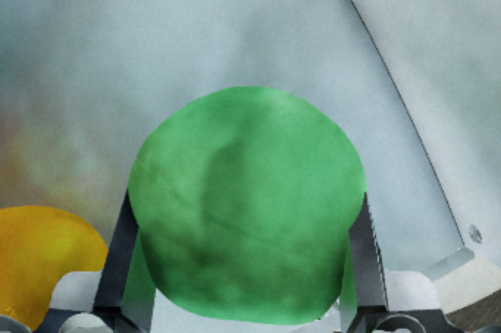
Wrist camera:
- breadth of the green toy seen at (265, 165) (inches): 2
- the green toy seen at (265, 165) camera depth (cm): 8
